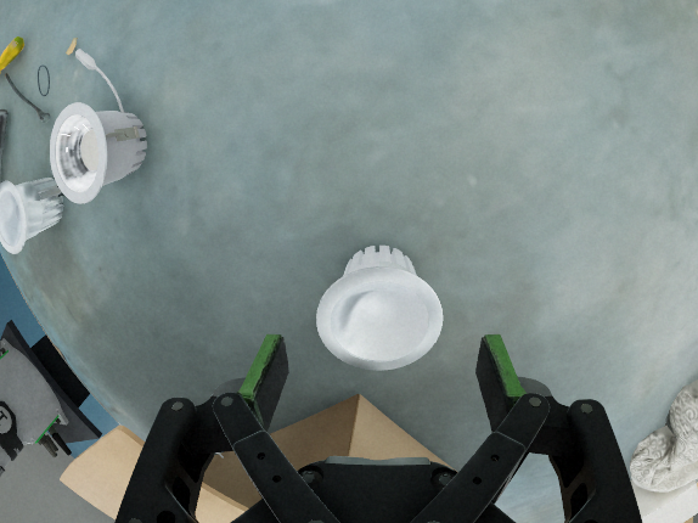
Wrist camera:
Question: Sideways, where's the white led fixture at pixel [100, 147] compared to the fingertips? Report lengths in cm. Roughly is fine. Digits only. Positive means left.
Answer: 16

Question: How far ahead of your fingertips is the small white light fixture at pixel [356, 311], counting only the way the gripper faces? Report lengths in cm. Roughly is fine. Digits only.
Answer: 3

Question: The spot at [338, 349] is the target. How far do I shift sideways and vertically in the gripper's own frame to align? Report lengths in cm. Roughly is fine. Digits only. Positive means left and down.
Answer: [2, 2]

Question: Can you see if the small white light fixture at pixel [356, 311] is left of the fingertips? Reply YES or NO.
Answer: YES

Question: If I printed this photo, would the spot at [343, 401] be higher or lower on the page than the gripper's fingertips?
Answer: lower

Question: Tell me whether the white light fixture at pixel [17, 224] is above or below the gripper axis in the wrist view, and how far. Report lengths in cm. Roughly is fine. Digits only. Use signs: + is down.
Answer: -5

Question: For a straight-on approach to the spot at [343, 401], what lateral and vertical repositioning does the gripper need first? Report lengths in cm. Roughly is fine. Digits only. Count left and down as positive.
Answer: [3, 13]

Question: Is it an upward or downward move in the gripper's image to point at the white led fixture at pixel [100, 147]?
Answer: up

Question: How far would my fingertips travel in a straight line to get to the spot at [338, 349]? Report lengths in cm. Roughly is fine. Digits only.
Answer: 4

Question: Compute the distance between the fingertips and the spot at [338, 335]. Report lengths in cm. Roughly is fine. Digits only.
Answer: 3

